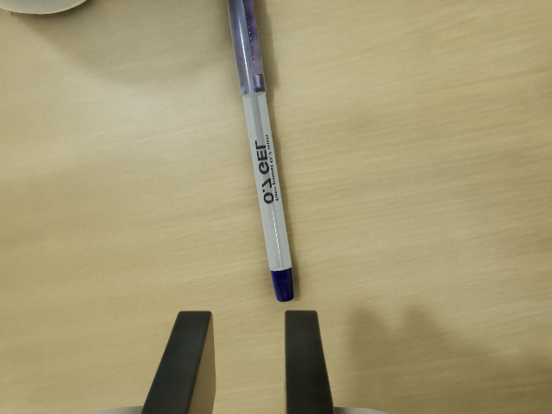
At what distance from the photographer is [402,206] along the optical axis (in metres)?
0.19

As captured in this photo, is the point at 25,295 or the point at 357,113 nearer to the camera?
the point at 357,113

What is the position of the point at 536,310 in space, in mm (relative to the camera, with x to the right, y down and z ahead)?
(111, 44, 191)

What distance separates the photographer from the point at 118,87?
0.20 metres

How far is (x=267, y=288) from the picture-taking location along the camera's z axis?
201 mm

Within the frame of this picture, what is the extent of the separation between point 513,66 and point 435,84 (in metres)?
0.03

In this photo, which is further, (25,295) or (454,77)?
(25,295)

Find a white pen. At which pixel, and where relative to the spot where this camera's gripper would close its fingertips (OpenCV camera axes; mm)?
(266, 151), offset (2, -56, 86)

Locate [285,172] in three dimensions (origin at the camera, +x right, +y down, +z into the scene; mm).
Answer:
(4, -15, 195)

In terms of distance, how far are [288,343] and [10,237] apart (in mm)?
182

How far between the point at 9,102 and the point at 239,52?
111 millimetres

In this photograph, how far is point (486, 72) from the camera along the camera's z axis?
0.18m

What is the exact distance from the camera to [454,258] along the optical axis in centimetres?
19.2

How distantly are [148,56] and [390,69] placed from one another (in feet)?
0.34

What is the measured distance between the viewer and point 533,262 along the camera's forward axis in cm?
18.9

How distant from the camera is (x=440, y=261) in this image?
19.3cm

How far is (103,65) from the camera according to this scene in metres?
0.20
